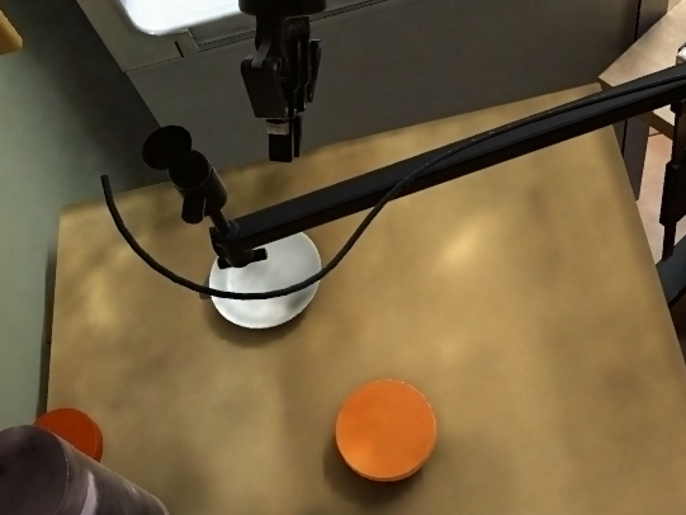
Pixel (537, 133) and the orange lidded container located at (402, 436): which one is nearer to the camera?
Answer:
Pixel (537, 133)
Give me the direct distance from pixel (389, 198) to the orange lidded container located at (402, 436). Say it as you would aloud.
Answer:
Two hundred twenty-five millimetres
Tell me the distance between pixel (192, 197) and pixel (537, 133). Say it as you would aloud.
Answer:
Two hundred six millimetres
Depth-wise, pixel (227, 283) or pixel (389, 198): which comes first?
Answer:
Pixel (389, 198)
What's farther from the viewpoint: pixel (387, 464) or pixel (12, 494)?
Answer:
Pixel (387, 464)
Quick one: depth of pixel (557, 136)? Say it as you would aloud.
Answer:
Five hundred nineteen millimetres
